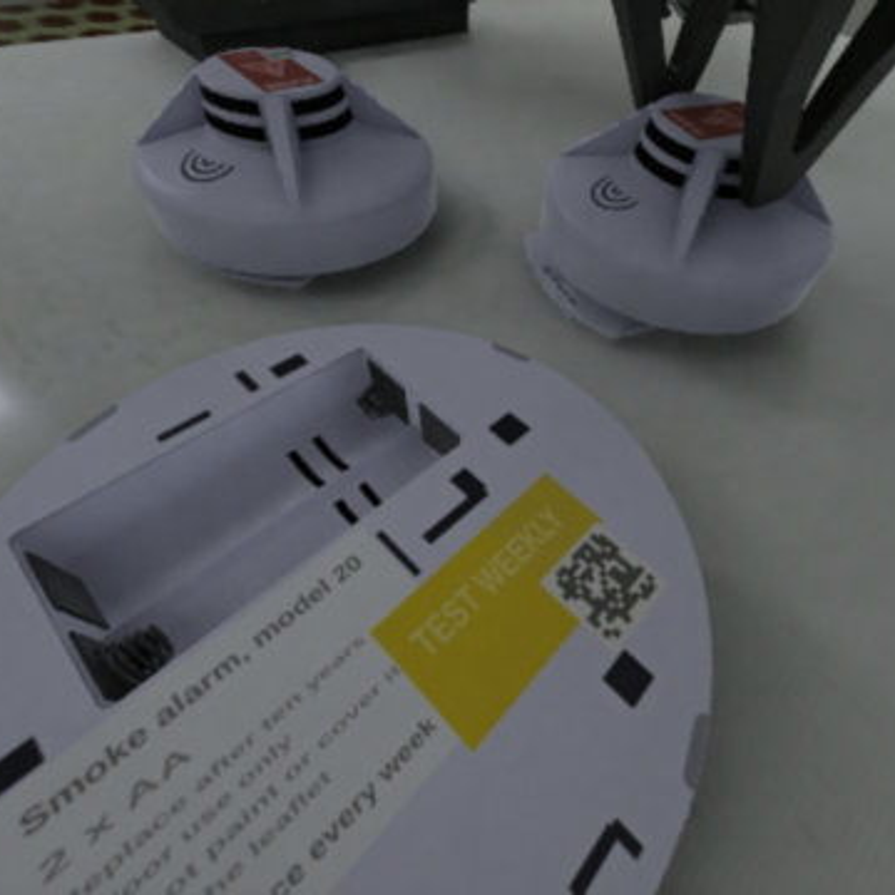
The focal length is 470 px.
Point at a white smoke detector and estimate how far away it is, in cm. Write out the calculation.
Position in the image: (679, 157)
Edge pixels: (628, 116), (740, 332)
Size in the image = √((740 − 628)² + (332 − 116)²) = 243 px
True size ≈ 7.4 cm
Depth = focal length × true size / size in the image = 470 × 7.4 / 243 = 14.3 cm
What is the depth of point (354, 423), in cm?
9.1
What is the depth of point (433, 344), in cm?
8.7
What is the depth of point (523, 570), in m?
0.06
